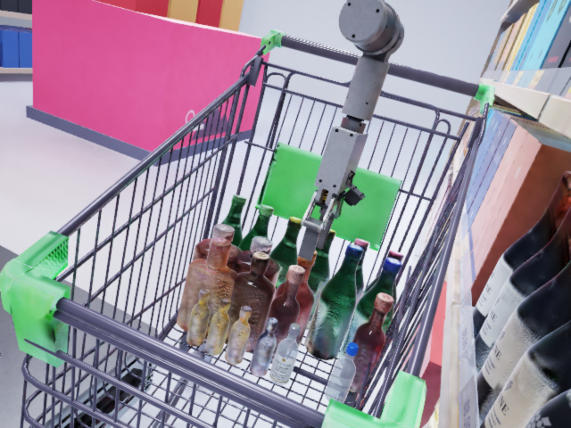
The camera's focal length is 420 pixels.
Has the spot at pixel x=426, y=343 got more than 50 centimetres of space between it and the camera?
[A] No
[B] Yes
[A]
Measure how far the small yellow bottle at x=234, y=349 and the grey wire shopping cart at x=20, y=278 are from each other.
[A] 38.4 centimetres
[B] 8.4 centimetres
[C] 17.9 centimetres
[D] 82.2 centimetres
[A]
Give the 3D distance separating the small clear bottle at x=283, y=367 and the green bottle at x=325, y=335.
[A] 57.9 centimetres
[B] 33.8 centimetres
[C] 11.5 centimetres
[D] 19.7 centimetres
[C]
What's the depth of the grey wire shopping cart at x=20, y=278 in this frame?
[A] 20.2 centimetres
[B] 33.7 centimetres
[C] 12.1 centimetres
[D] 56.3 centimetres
[B]
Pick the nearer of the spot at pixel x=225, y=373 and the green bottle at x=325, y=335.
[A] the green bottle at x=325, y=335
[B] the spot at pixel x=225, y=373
[B]
